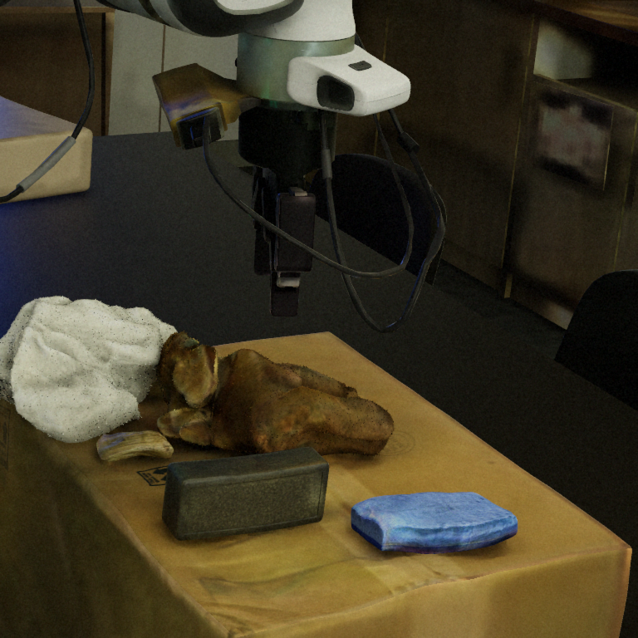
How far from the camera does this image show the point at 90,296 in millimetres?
2339

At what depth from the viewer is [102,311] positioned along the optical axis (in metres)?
1.365

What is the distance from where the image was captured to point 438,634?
3.760ft

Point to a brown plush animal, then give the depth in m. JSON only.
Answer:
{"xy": [242, 386], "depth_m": 1.300}

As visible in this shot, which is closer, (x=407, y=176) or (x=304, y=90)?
(x=304, y=90)

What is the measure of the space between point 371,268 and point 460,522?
140.4 centimetres

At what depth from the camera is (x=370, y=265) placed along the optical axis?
8.423 feet

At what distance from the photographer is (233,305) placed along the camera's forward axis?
2352 mm

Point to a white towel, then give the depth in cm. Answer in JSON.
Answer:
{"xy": [74, 378], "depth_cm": 130.6}

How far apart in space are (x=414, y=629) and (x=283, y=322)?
1.197m

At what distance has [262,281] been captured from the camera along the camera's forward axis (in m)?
2.459

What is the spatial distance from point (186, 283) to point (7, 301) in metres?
0.282

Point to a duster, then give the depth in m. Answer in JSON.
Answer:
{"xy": [236, 481], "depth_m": 1.156}

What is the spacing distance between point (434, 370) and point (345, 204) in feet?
3.065

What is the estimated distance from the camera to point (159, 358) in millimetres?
1366

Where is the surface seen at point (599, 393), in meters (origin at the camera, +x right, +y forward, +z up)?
(0.382, 2.151, -0.101)

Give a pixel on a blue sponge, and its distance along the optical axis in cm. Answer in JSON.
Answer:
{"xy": [385, 516], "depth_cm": 116.2}

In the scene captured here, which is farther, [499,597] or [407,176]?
[407,176]

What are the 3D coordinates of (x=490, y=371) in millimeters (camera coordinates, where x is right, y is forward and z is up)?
(238, 2192, -73)

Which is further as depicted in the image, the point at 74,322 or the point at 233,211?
the point at 233,211

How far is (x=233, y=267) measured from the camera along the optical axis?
2509 mm
